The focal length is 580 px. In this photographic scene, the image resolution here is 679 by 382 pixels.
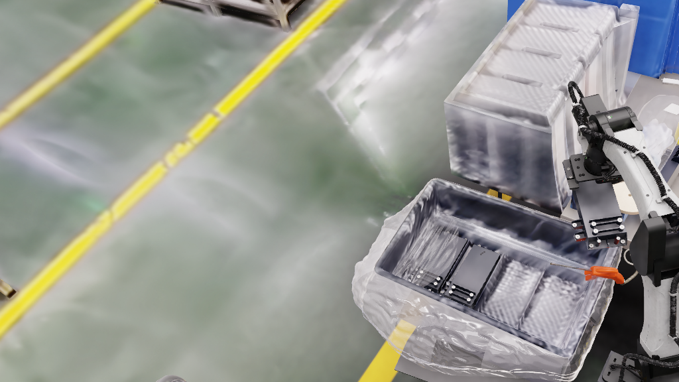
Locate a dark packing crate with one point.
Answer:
[443,193]

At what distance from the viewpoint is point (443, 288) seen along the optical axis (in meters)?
1.602

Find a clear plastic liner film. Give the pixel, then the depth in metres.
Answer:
(384,296), 1.490 metres

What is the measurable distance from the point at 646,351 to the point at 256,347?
150.4 centimetres

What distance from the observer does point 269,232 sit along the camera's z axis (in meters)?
2.628

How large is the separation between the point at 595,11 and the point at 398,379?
1.345 metres

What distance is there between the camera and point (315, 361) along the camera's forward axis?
2.176 metres

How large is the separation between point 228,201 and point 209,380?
35.12 inches

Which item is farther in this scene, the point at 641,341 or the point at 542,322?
the point at 542,322

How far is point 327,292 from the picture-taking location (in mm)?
2356

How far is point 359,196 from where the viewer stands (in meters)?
2.641

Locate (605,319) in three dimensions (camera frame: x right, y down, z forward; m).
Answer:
(0.929, 0.449, 2.026)

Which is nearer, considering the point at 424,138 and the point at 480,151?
the point at 480,151

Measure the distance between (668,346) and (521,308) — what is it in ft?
1.544

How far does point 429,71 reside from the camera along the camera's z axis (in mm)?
3077

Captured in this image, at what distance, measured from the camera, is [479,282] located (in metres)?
1.575

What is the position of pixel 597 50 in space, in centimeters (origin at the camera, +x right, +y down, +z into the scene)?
(65.8, -35.9, 147.6)

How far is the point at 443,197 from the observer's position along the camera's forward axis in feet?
5.606
